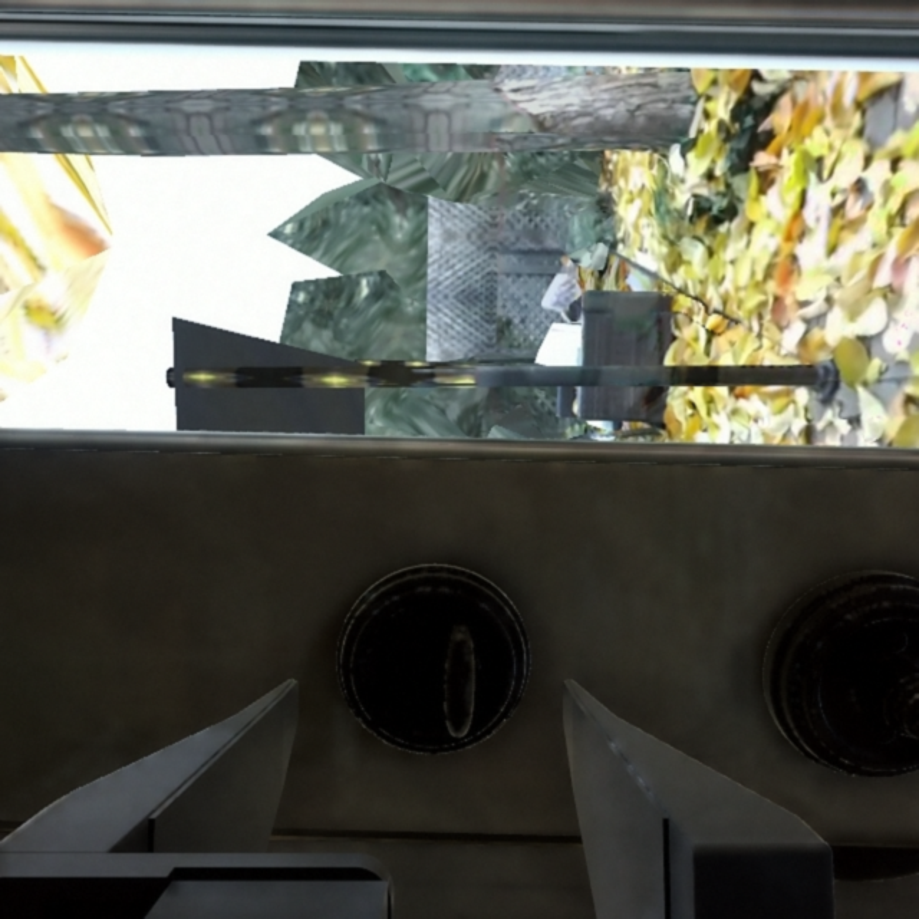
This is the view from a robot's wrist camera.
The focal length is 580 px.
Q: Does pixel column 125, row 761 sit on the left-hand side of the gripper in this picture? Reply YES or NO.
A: YES
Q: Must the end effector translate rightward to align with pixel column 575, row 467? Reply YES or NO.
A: YES
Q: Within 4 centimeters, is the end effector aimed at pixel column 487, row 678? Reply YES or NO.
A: YES
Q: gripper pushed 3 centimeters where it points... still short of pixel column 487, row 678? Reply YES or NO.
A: NO
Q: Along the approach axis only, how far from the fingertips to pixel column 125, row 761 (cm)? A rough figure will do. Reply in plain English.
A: The fingertips would come level with pixel column 125, row 761 after a forward move of 4 centimeters.
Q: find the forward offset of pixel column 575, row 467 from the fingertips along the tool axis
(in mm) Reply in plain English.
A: The forward distance from the fingertips along the gripper's pointing direction to pixel column 575, row 467 is 18 millimeters.
